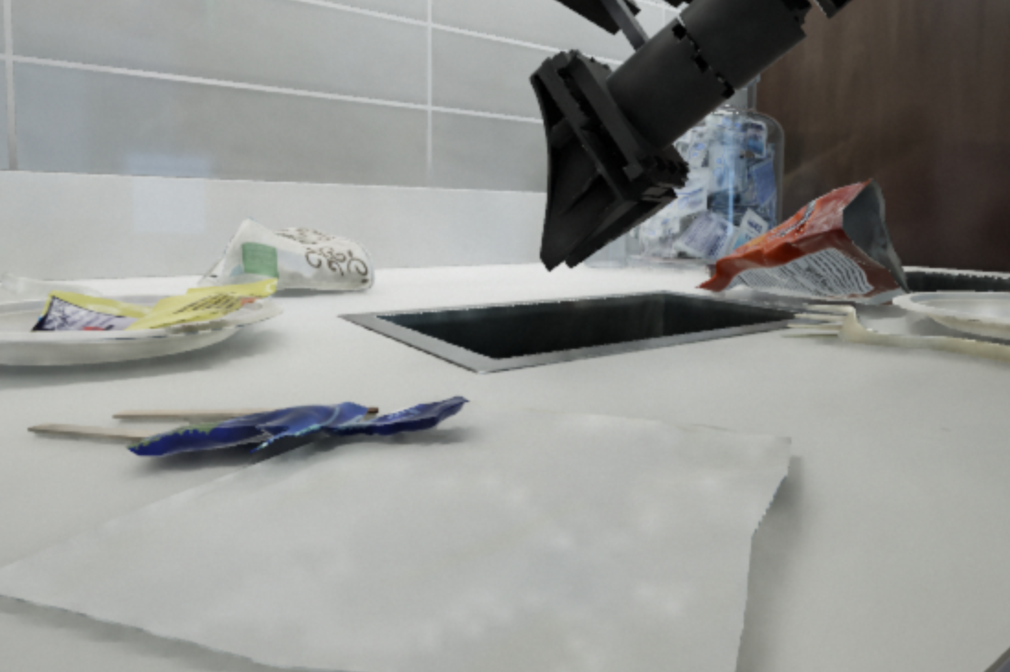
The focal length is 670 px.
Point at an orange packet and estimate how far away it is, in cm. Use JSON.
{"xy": [840, 232], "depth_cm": 47.0}
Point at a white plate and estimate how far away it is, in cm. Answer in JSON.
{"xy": [959, 314], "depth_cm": 36.3}
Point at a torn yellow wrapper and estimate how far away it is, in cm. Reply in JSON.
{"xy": [89, 314], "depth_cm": 31.6}
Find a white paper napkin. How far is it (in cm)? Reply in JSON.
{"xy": [612, 581], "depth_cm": 11.2}
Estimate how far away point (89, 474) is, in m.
0.165
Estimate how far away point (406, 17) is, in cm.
81.5
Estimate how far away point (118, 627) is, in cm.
10.5
